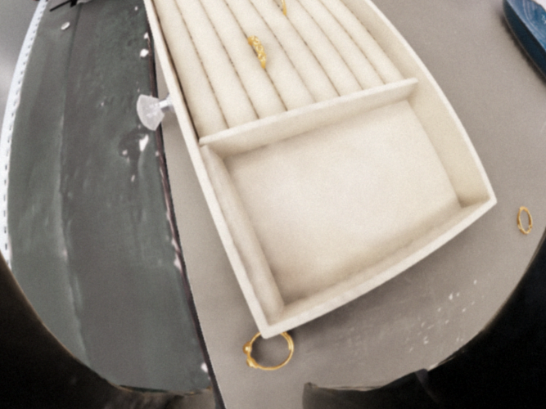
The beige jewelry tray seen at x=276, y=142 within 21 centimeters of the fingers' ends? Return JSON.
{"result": true}
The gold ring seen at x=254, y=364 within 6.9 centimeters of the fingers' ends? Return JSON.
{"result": true}
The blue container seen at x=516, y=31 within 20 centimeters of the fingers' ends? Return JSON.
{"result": false}
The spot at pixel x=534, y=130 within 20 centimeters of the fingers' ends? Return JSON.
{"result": false}
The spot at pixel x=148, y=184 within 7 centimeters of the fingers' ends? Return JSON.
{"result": false}
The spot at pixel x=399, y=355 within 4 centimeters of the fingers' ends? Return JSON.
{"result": false}
